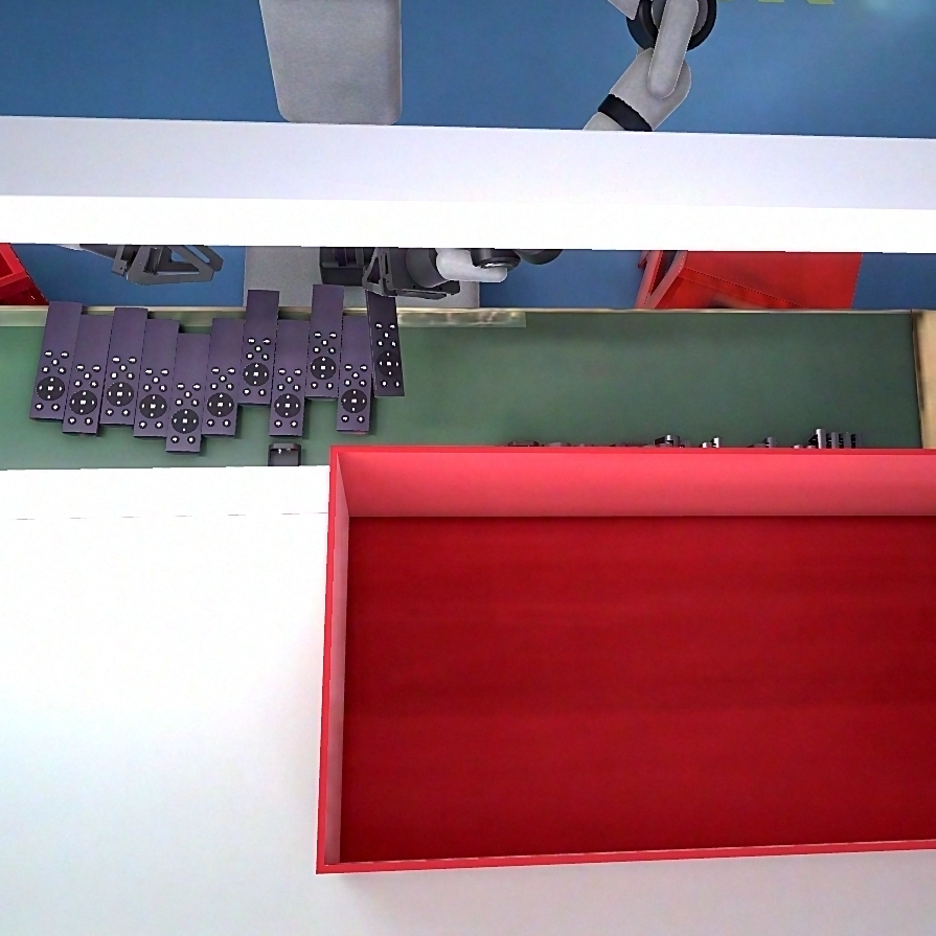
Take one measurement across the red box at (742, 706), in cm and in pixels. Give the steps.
Real span ≈ 33.2 cm
Edge pixels: (732, 447), (749, 856)
Apparent span = √((749 - 732)² + (856 - 447)²) = 409 px
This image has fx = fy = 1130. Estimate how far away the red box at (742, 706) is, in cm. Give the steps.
Depth = focal length · real span / apparent span = 1130 · 33.2 / 409 = 91.7 cm
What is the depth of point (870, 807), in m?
0.922
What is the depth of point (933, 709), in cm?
95.6
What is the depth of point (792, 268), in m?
2.082
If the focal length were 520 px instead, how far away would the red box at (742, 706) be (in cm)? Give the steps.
Depth = focal length · real span / apparent span = 520 · 33.2 / 409 = 42.2 cm
